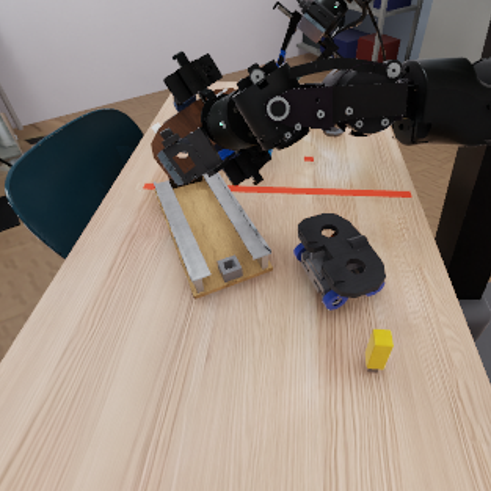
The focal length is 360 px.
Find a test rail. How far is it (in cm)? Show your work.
Location: (212, 214)
Edges: (172, 241), (246, 214)
Apparent size = √((246 - 172)² + (241 - 214)²) = 79 px
True size ≈ 12.5 cm
Depth = focal length · true size / apparent size = 360 · 12.5 / 79 = 57.0 cm
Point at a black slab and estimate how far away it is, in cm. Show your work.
Location: (344, 275)
Edges: (307, 274), (367, 238)
Apparent size = √((367 - 307)² + (274 - 238)²) = 70 px
True size ≈ 9.5 cm
Depth = focal length · true size / apparent size = 360 · 9.5 / 70 = 48.9 cm
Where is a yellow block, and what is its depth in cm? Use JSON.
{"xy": [377, 363], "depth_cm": 40.0}
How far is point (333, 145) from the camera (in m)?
0.81
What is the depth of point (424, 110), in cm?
29.7
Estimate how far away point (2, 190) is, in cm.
190.6
